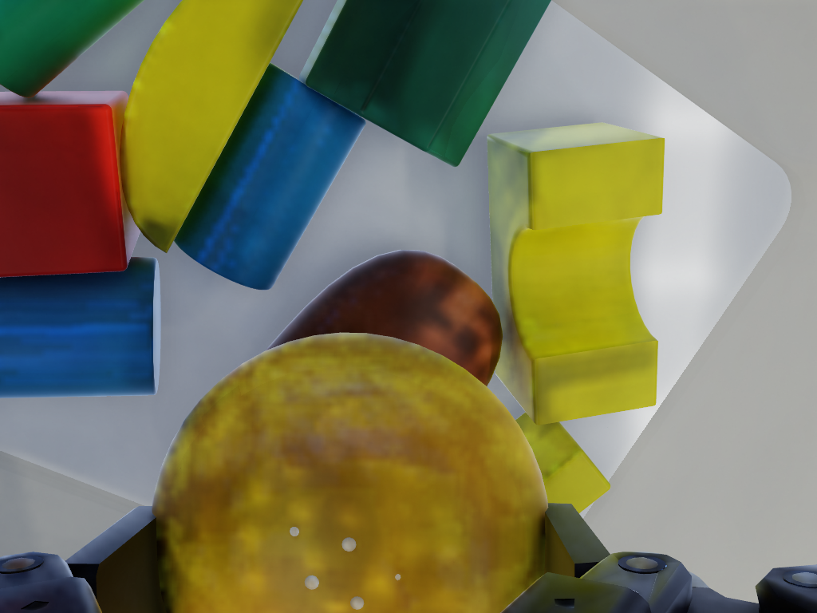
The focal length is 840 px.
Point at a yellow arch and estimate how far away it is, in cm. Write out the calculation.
Location: (569, 258)
Endpoints: (575, 125), (584, 417)
Span in the image = sqrt((584 - 575)^2 + (417 - 125)^2) = 292 px
Actual span: about 6.4 cm
Depth = focal length * actual span / span in the image = 840 * 6.4 / 292 = 18.4 cm
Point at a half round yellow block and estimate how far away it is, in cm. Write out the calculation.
Location: (161, 175)
Endpoints: (137, 74), (234, 126)
Span in the image = sqrt((234 - 137)^2 + (126 - 74)^2) = 110 px
Actual span: about 1.9 cm
Depth = focal length * actual span / span in the image = 840 * 1.9 / 110 = 14.5 cm
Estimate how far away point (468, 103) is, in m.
0.16
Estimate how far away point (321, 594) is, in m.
0.13
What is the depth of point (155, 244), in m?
0.16
